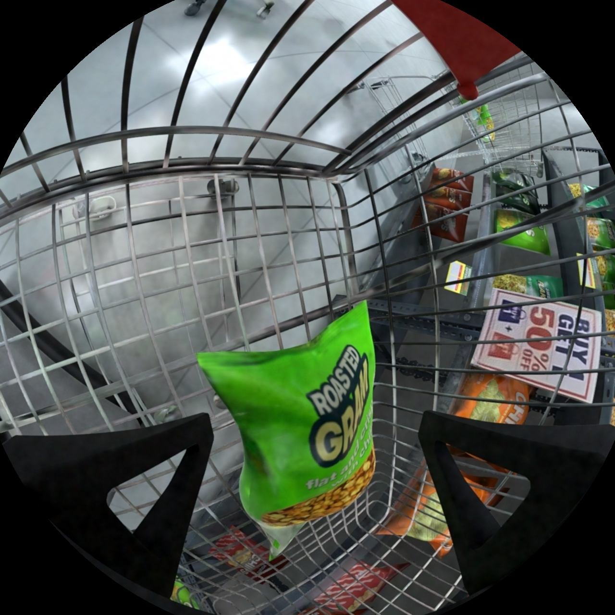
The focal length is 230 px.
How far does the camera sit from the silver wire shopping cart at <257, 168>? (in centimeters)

Somewhere near 14.0cm.

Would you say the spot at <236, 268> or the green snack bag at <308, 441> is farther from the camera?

The spot at <236, 268> lies farther out.

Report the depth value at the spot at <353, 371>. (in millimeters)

The camera is 141mm from the spot at <353, 371>.

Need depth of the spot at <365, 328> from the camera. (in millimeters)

The depth is 188mm.

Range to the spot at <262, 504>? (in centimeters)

I'd estimate 10.2cm.

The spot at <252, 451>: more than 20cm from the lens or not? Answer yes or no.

No.

